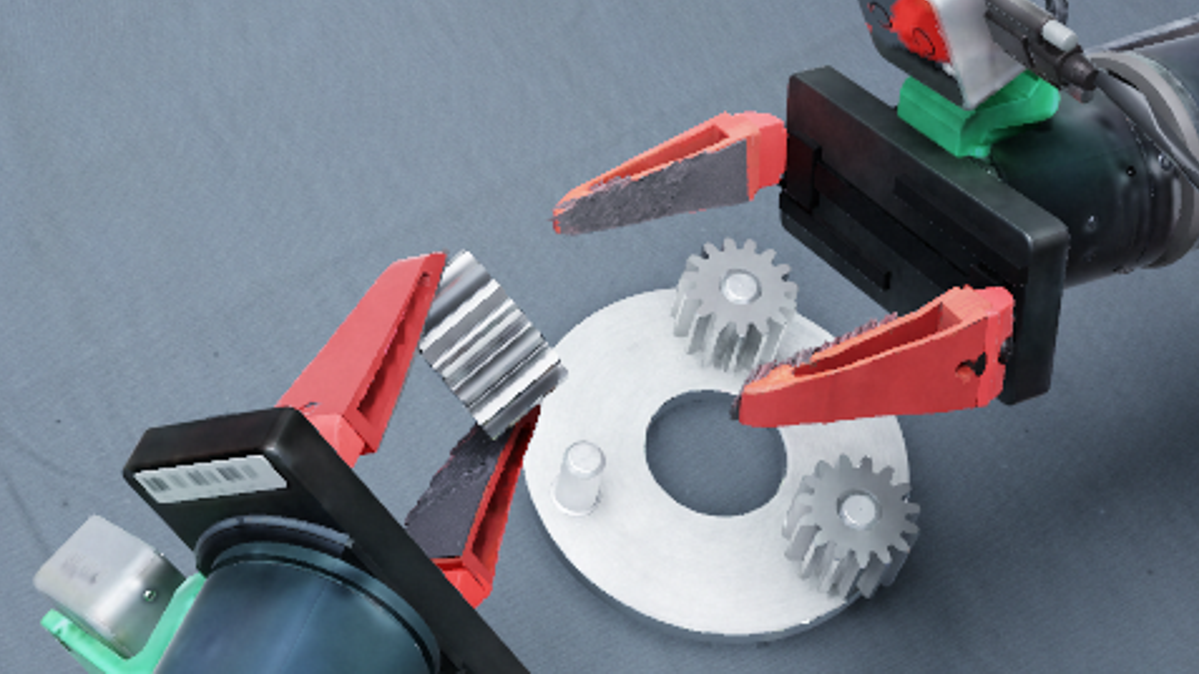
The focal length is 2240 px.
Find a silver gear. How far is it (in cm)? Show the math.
Pixel: (498, 391)
Opposite edges: (437, 294), (534, 406)
Apparent span = sqrt((534 - 437)**2 + (406 - 294)**2) = 148 px
True span ~ 3.8 cm
Depth = focal length * true span / apparent span = 2240 * 3.8 / 148 = 57.5 cm
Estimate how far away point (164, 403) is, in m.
0.780
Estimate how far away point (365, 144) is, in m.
0.858
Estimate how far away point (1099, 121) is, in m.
0.602
